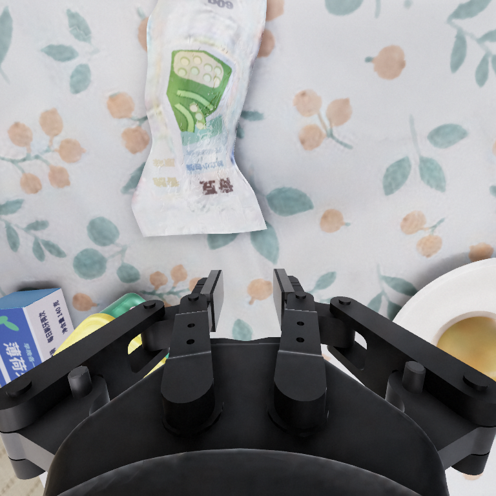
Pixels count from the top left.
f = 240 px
The gripper's remaining advance to be level with the point at <222, 94> is 6.2 cm.
From the hand's current position, the point at <463, 324> is to the right.
The off-center distance of the point at <438, 287> from the gripper centerline is 18.6 cm to the right.
In the photo, the point at <222, 94> is found to the left of the gripper.
The up/down move of the end effector in its own frame that lines it up with the point at <222, 94> is 12.6 cm up.
